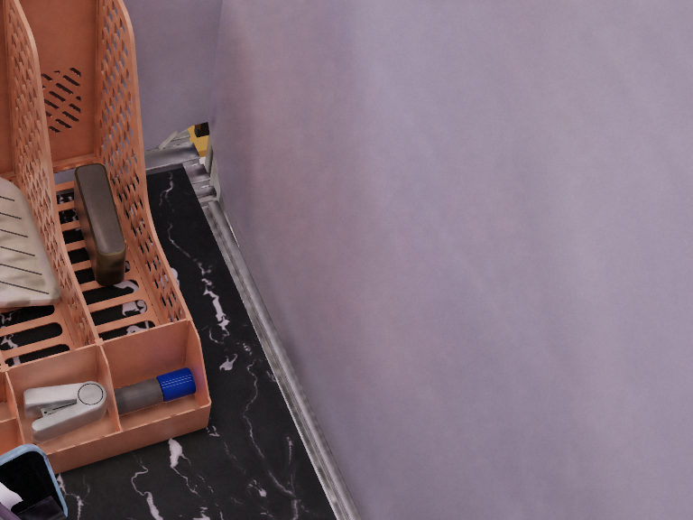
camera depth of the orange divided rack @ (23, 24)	107.3 centimeters
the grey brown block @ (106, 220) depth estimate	124.1 centimeters
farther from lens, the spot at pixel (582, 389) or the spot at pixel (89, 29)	the spot at pixel (89, 29)
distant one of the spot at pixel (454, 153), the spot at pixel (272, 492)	the spot at pixel (272, 492)
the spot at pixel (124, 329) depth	124.4 centimeters
